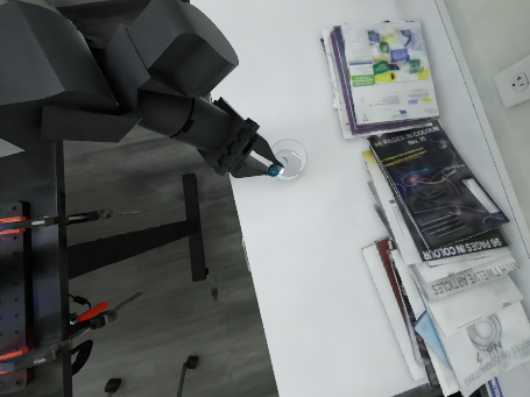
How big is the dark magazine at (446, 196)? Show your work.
Physical size ≈ 28.2 cm
Endpoints: (409, 129), (470, 237)
Apparent size = √((470 - 409)² + (237 - 129)²) = 124 px
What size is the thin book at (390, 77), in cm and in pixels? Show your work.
Physical size ≈ 26.0 cm
Endpoints: (382, 23), (398, 120)
Apparent size = √((398 - 382)² + (120 - 23)²) = 98 px
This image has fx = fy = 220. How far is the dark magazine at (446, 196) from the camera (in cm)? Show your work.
Distance = focal length · physical size / apparent size = 220 · 28.2 / 124 = 50.0 cm
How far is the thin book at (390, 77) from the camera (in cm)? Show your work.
Distance = focal length · physical size / apparent size = 220 · 26.0 / 98 = 58.4 cm
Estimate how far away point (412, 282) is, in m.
0.49
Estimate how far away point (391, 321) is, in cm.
51.0
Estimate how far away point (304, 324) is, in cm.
50.5
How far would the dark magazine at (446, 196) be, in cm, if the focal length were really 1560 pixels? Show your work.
Distance = focal length · physical size / apparent size = 1560 · 28.2 / 124 = 354.8 cm
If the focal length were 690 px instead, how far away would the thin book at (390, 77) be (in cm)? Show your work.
Distance = focal length · physical size / apparent size = 690 · 26.0 / 98 = 183.1 cm
